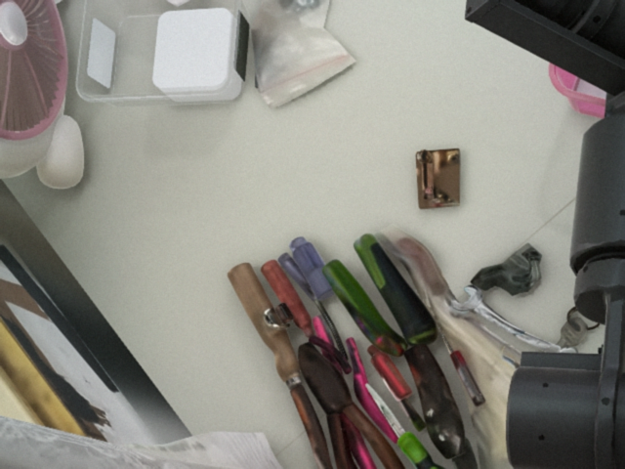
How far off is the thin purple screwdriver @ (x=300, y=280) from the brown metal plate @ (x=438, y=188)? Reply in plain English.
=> It comes to 0.15 m.
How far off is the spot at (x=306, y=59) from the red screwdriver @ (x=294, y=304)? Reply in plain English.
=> It comes to 0.24 m.
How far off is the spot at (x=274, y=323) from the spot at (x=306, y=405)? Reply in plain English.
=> It comes to 0.08 m.
